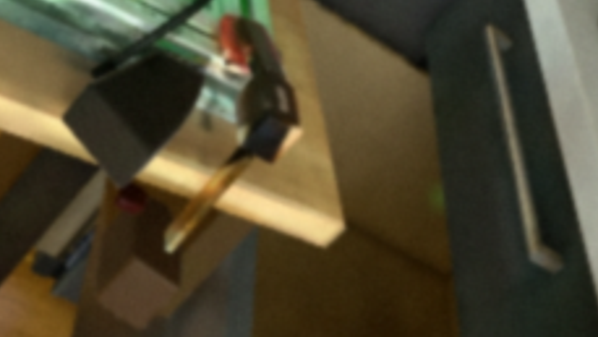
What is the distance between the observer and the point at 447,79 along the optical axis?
1.247 m

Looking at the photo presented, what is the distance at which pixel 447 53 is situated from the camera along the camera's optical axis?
1277 millimetres

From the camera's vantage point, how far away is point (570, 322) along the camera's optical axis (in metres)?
0.877

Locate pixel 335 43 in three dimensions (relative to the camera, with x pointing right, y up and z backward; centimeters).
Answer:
(4.4, 14.9, -133.7)

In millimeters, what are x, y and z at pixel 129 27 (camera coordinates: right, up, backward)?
(-89, 75, -601)

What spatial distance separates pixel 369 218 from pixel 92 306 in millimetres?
498

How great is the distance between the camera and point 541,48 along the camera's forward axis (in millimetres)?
1073

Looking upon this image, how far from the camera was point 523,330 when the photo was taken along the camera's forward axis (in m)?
0.923

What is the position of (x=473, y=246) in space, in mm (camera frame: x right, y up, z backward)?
(164, -73, -1045)

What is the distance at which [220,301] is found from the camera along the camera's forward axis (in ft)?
2.842

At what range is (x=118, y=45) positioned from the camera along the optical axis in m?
0.613

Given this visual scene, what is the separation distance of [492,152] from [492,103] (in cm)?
6.9

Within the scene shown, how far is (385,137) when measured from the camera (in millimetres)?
1431

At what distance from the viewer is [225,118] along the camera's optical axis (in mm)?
658
